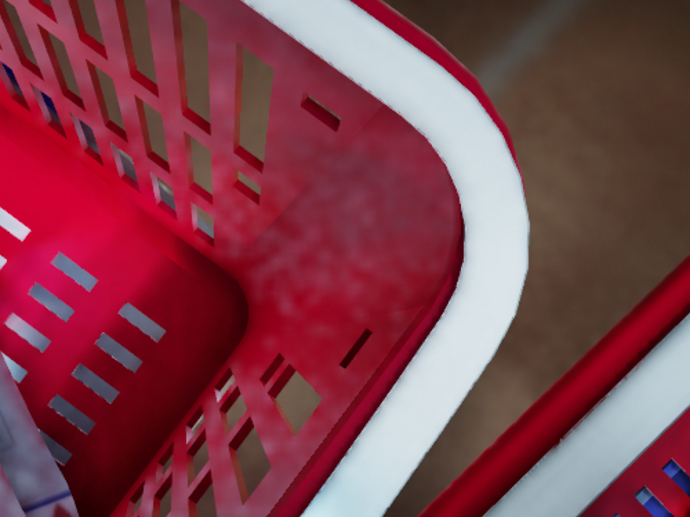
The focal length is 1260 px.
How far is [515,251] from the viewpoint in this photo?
0.546 feet

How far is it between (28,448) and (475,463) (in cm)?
21.0

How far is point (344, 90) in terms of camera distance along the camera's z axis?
0.604ft

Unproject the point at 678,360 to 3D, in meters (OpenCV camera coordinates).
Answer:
(0.043, 0.013, 0.163)

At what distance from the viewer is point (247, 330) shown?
0.369m

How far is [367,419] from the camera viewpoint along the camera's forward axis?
169 millimetres

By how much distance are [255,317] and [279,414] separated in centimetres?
14.1

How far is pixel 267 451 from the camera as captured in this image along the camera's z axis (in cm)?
20.4

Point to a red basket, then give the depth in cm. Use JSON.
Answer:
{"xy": [389, 323], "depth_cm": 18.5}

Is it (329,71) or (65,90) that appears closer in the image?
(329,71)

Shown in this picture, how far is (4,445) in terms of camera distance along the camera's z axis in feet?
1.139

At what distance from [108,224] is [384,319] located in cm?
20.1

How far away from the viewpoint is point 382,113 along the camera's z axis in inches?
7.16

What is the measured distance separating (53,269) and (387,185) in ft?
0.650

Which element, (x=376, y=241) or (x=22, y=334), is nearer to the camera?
(x=376, y=241)

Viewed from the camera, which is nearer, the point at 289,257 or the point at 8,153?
the point at 289,257

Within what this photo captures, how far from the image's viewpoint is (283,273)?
1.007 feet

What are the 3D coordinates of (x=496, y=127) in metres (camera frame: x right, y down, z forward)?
(0.020, -0.018, 0.169)
